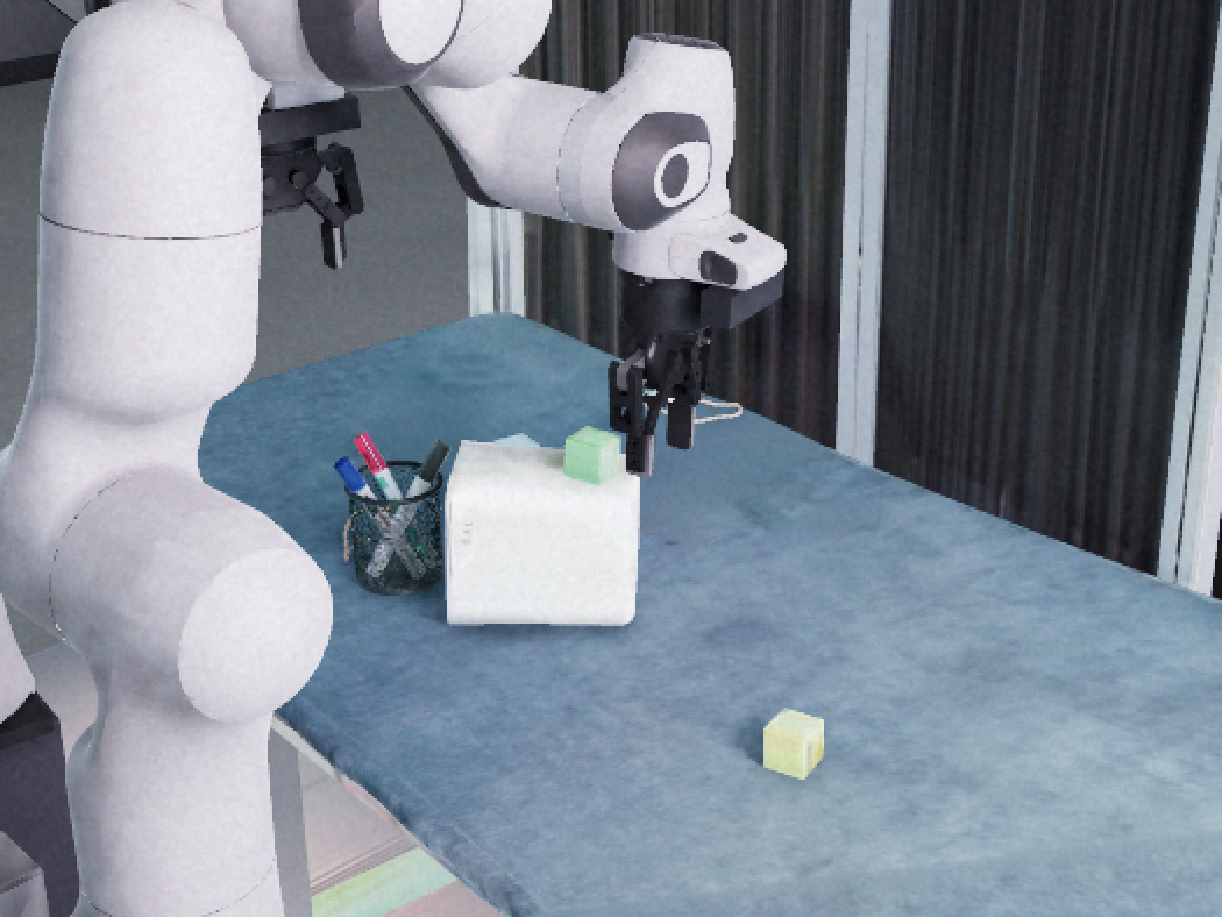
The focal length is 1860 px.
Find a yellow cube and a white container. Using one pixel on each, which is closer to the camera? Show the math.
Yellow cube: pixel (787, 752), depth ~ 140.0 cm
White container: pixel (569, 571), depth ~ 158.9 cm
Depths: 140.0 < 158.9
Closer: yellow cube
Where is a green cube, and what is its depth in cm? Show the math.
Position in the image: (585, 448)
Opposite edges: (589, 483), (595, 428)
Apparent size = sqrt((595 - 589)**2 + (483 - 428)**2) = 55 px
Real size ~ 4.9 cm
Distance = focal length * real size / apparent size = 1860 * 4.9 / 55 = 165.7 cm
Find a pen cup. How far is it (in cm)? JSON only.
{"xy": [396, 576], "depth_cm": 166.5}
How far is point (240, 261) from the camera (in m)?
0.943
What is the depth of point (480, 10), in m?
1.084
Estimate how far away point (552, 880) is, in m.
1.293
